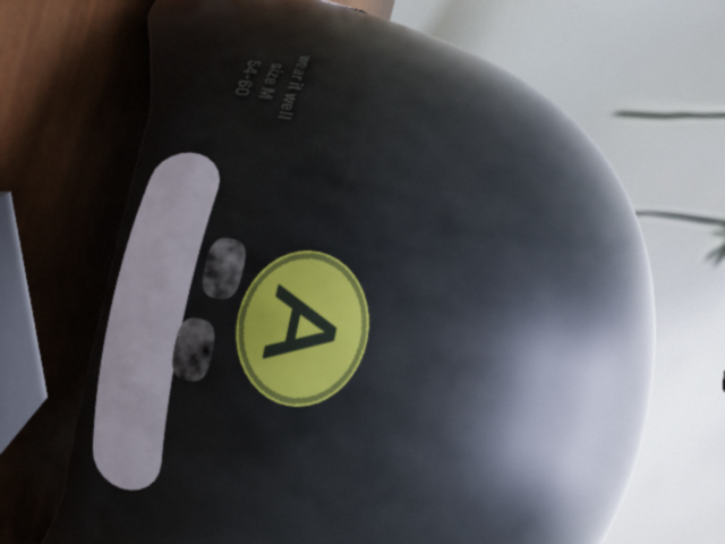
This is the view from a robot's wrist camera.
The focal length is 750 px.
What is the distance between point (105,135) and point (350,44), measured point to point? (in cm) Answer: 6.7 cm
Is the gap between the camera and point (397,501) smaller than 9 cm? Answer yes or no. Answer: no
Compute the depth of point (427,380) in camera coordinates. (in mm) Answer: 147 mm
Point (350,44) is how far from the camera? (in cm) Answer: 18.0 cm
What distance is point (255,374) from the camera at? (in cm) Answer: 14.3 cm
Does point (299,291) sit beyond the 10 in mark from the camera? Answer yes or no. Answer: no
